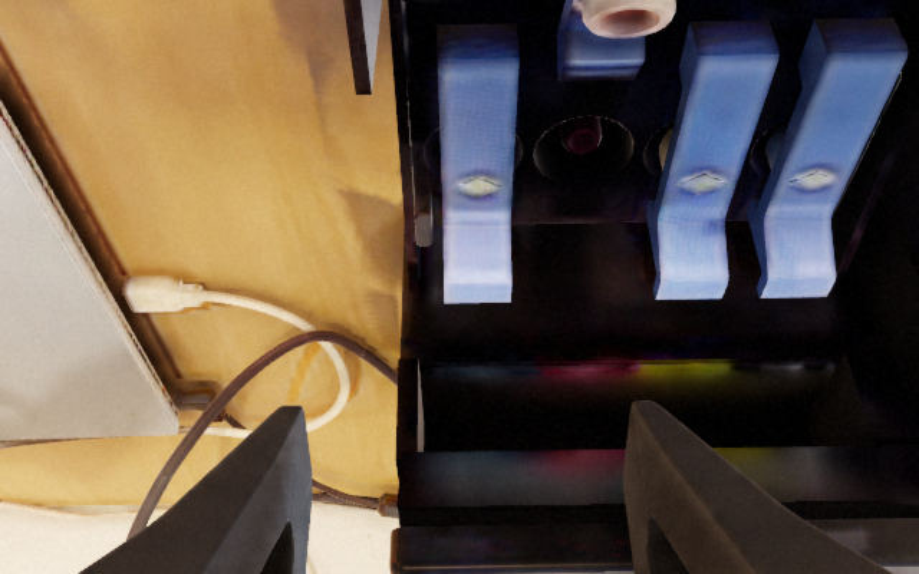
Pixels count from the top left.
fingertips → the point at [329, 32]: 18.6 cm
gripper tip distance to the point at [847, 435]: 7.8 cm
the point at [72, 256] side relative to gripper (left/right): left
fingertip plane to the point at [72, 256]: 19.1 cm
